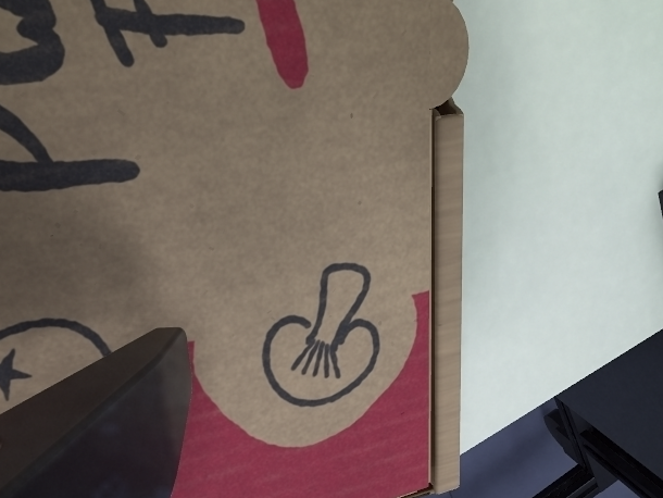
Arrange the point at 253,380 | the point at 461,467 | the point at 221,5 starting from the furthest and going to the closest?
the point at 461,467
the point at 253,380
the point at 221,5

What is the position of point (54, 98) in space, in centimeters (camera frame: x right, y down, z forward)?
(-3.8, -2.1, 10.6)

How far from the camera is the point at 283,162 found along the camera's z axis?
122 millimetres

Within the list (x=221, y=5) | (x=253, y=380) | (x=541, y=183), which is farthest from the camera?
(x=541, y=183)

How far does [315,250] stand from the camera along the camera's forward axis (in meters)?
0.13

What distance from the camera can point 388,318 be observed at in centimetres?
14.0

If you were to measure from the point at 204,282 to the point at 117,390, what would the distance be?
0.04m

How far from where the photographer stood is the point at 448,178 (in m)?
0.14

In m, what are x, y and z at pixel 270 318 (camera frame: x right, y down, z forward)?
(-0.010, 0.012, 0.131)

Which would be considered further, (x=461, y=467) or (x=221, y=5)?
(x=461, y=467)

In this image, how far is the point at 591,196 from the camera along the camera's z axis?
0.20 m

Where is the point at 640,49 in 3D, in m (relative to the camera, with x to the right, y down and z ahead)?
(0.079, -0.051, 0.195)

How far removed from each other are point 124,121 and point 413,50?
47 millimetres

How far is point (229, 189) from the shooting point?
12.0 cm

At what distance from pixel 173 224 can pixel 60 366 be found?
0.093ft

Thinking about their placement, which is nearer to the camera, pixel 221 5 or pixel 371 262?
pixel 221 5

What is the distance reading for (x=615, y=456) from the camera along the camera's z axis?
3.714ft

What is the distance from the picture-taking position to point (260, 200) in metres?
0.12

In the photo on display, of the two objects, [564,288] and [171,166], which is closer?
[171,166]

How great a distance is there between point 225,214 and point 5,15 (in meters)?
0.04

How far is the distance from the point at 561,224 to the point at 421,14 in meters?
0.10

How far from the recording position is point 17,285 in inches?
4.44

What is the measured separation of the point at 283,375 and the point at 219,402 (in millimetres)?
12
